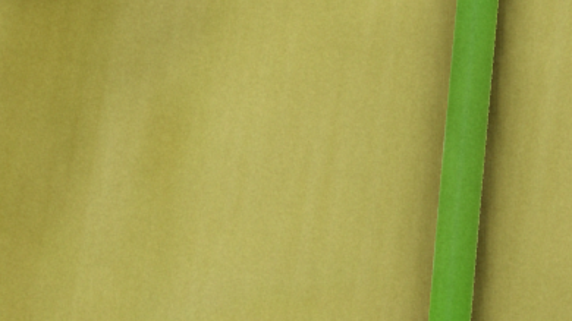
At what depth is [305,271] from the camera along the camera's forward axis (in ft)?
0.564

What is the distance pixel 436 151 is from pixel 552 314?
0.026m

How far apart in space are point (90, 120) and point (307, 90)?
33mm

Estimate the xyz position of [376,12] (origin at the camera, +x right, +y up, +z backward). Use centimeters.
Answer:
(1.2, 2.0, -17.0)

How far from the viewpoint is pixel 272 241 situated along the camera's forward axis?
6.84 inches

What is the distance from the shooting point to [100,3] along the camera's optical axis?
184 millimetres

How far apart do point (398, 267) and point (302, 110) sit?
0.025m

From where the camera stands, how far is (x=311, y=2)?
17.3 centimetres

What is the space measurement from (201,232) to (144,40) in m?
0.028

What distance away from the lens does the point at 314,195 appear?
17.2 centimetres

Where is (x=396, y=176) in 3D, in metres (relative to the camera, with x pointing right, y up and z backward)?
(0.015, -0.002, -0.168)

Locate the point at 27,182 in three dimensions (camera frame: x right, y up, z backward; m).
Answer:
(-0.037, -0.003, -0.187)

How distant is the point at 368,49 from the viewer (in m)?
0.170

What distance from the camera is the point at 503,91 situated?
164 mm

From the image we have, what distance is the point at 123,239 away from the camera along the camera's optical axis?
0.594 ft

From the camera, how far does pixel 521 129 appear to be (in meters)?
0.163

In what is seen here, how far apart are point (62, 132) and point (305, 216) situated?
1.51 inches
